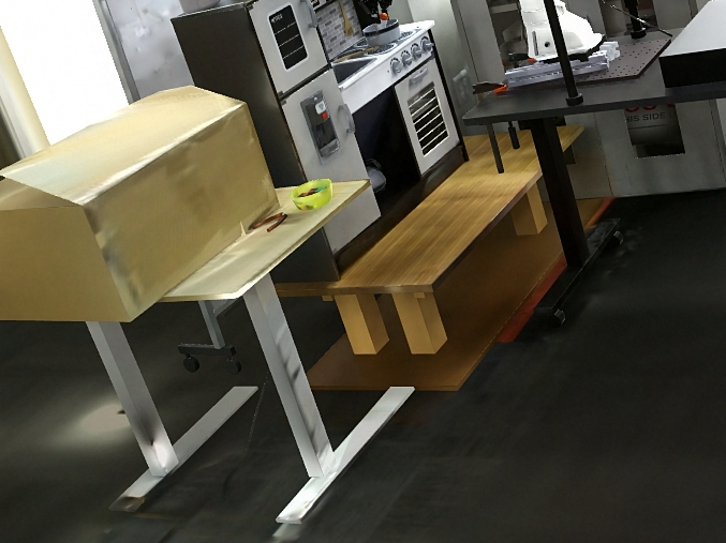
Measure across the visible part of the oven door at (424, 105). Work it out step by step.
Real size: about 31.8 cm
Edge pixels: (414, 71), (440, 157)
Size in the image = sqrt((440 - 414)^2 + (157 - 71)^2) = 90 px
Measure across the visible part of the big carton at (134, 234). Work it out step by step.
Real size: about 49.1 cm
Edge pixels: (81, 129), (165, 294)
Size in the image = sqrt((165 - 81)^2 + (294 - 129)^2) = 185 px
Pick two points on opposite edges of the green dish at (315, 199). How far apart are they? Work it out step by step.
Real size: about 11.2 cm
Edge pixels: (292, 200), (332, 190)
Size in the image = sqrt((332 - 292)^2 + (200 - 190)^2) = 41 px
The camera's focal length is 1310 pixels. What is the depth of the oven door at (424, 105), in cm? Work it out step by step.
Depth = focal length * real size / size in the image = 1310 * 31.8 / 90 = 462.9 cm
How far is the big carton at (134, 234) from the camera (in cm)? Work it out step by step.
Depth = focal length * real size / size in the image = 1310 * 49.1 / 185 = 347.7 cm
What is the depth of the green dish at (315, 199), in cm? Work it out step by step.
Depth = focal length * real size / size in the image = 1310 * 11.2 / 41 = 357.9 cm
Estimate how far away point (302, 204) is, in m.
3.569
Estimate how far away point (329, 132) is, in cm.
401.3
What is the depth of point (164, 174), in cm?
331.3
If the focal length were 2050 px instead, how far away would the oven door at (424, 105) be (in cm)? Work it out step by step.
Depth = focal length * real size / size in the image = 2050 * 31.8 / 90 = 724.3 cm
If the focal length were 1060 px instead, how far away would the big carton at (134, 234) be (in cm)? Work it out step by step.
Depth = focal length * real size / size in the image = 1060 * 49.1 / 185 = 281.3 cm
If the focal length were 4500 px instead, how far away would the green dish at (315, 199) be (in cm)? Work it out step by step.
Depth = focal length * real size / size in the image = 4500 * 11.2 / 41 = 1229.3 cm
